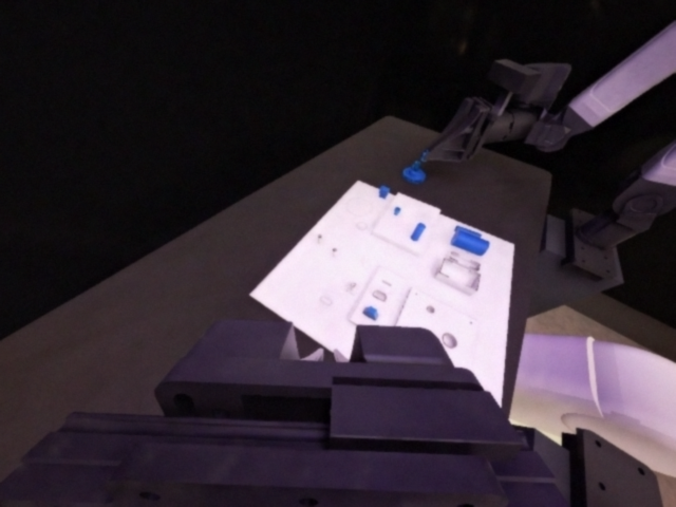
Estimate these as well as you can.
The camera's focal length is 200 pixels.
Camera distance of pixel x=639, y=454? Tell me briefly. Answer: Roughly 11.5 inches from the viewpoint.
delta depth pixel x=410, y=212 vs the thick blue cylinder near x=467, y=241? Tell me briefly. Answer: That's about 2.3 inches.
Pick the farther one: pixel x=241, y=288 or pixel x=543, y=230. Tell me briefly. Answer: Looks like pixel x=543, y=230.
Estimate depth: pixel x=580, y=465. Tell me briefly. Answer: Its depth is about 8.9 inches.
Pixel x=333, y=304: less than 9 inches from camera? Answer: no
